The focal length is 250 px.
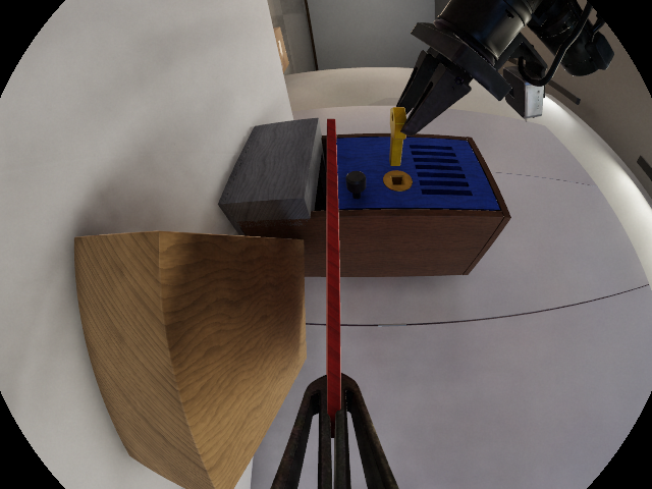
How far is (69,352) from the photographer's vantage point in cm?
7.1

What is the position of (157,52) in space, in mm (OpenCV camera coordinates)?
(-134, -152, 120)

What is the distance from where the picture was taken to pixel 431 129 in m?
0.704

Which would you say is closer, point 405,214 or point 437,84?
point 437,84

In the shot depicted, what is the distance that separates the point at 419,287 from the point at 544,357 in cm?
27.9

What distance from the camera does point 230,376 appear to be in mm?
112

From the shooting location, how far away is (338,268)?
0.078 meters

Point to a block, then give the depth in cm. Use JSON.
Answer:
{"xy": [231, 343], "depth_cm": 11.8}

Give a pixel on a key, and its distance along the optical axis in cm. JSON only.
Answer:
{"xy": [396, 114], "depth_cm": 18.7}

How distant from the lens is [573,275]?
1.124 ft

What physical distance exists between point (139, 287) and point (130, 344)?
0.095 feet

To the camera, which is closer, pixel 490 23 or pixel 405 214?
pixel 490 23

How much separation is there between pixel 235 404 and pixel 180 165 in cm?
18.6

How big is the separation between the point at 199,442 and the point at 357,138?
0.352 meters

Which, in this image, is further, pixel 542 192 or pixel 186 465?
pixel 542 192

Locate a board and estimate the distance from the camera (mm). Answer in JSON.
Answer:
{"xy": [333, 396], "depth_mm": 63}

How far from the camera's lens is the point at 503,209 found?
0.740 ft

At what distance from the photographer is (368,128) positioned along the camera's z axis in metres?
0.737

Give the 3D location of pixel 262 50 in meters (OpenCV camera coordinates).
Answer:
(-0.107, -0.325, 0.314)

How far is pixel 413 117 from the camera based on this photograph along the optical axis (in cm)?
17.2
